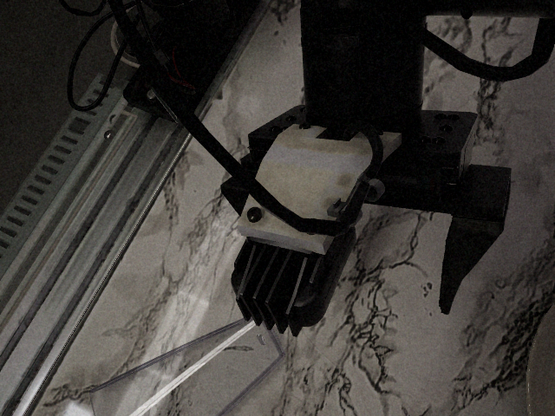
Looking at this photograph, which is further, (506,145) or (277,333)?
(506,145)

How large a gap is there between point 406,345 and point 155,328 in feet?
0.62

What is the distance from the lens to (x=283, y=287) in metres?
0.16

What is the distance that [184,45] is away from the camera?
17.40 inches

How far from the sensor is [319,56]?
0.20 metres

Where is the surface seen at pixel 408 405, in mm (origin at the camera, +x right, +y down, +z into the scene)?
(89, 135, 318)

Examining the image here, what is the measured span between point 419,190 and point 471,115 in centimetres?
6.3

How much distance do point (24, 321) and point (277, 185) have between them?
31.8 centimetres

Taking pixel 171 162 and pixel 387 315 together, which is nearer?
pixel 387 315

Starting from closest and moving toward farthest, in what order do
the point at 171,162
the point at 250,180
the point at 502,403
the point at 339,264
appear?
the point at 250,180 → the point at 339,264 → the point at 502,403 → the point at 171,162

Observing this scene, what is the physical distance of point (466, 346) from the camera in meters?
0.33

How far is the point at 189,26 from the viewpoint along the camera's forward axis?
0.42m

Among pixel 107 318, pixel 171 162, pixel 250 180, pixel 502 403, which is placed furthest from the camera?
pixel 171 162

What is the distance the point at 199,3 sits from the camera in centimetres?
39.8

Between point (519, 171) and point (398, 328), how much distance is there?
0.520ft

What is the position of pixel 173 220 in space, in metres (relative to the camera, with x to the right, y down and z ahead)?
(-0.089, 0.011, 0.396)

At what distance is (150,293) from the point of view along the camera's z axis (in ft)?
1.23

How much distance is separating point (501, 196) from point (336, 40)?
0.313ft

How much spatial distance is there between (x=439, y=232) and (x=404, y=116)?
0.577ft

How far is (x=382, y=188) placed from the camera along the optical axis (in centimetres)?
17.0

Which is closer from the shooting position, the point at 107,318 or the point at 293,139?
the point at 293,139

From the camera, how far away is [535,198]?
1.168ft

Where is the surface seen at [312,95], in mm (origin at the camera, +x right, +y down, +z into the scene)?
(16, -52, 214)
